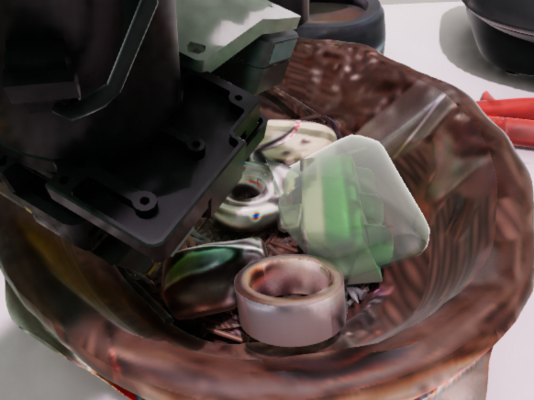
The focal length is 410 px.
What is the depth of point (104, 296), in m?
0.176
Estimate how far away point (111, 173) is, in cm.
11.0
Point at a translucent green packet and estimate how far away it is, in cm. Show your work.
Position in the image: (368, 199)
Edges: (298, 245), (404, 183)
Apparent span = sqrt((404 - 298)^2 + (245 - 183)^2) = 123 px
Actual span: about 5.5 cm
Depth = focal length * actual span / apparent span = 410 * 5.5 / 123 = 18.3 cm
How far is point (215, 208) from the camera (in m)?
0.121
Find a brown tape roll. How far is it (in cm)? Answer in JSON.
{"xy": [274, 276], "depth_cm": 17.7}
